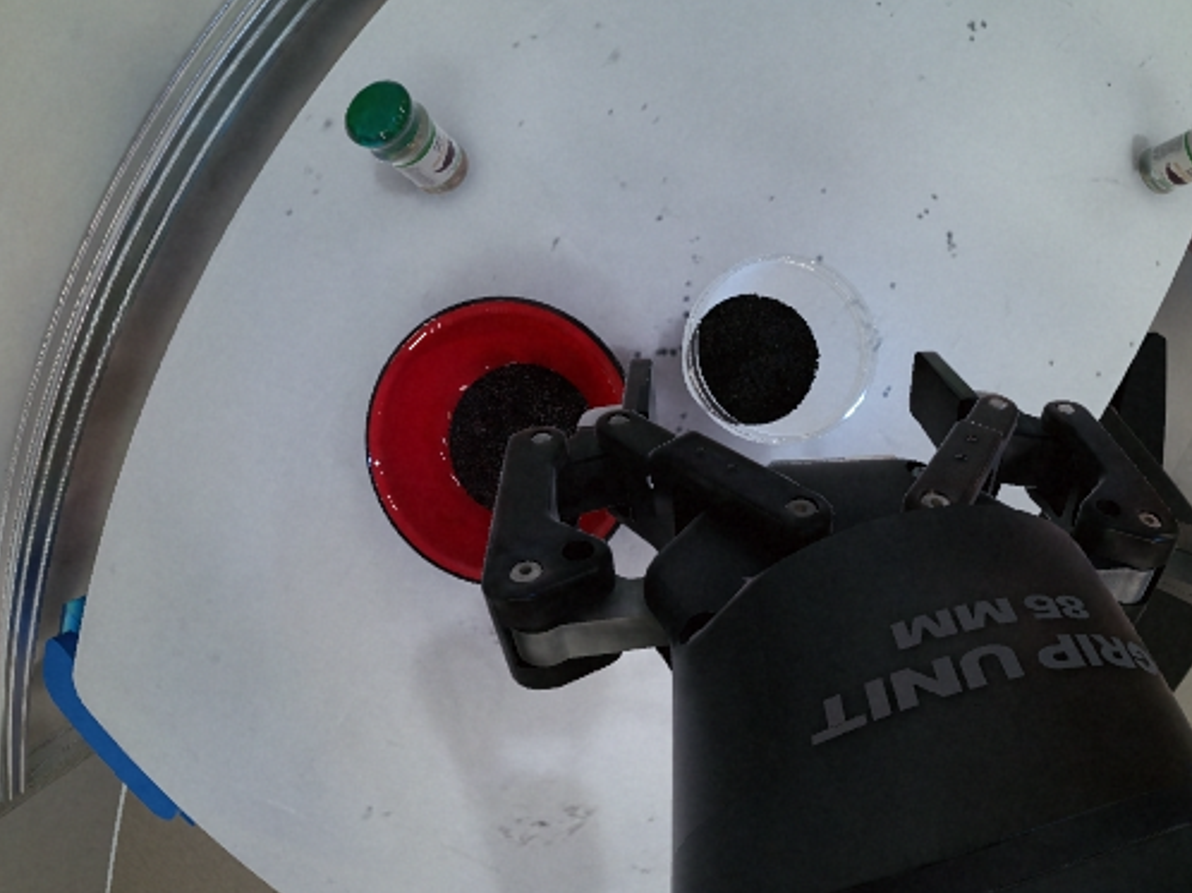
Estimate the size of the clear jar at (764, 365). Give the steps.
Actual size ≈ 6.3 cm
Endpoints: (712, 418), (849, 281)
Size in the image = √((849 - 712)² + (418 - 281)²) = 194 px
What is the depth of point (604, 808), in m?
0.410
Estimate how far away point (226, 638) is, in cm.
41.4
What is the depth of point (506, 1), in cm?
34.5
